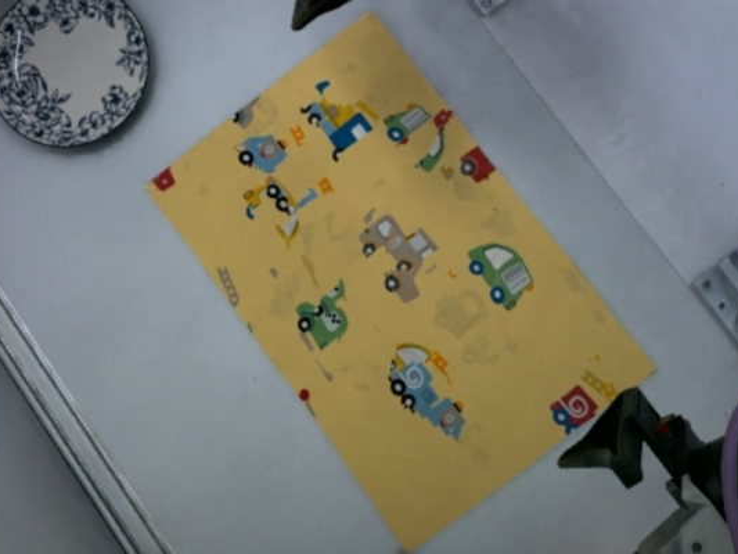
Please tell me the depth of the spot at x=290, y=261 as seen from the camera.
1.023 m
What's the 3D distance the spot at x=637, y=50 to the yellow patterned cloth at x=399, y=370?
0.483 m
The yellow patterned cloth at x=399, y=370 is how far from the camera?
1.002 m
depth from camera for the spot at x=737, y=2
0.987 m
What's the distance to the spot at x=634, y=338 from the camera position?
0.978 m
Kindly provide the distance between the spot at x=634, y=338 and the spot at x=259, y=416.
0.464 m
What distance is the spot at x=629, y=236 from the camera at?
0.986 m
